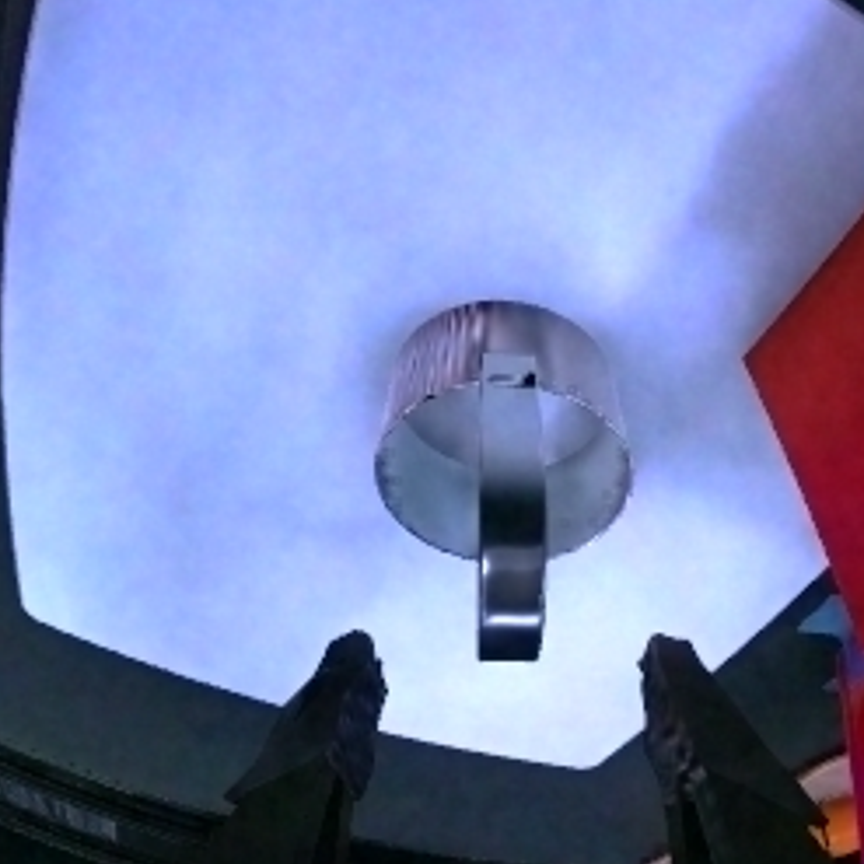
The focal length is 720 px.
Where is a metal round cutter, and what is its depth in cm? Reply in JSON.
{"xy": [442, 501], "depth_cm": 18.2}
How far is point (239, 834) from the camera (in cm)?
8.1
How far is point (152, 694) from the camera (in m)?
0.296
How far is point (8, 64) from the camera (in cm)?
13.5
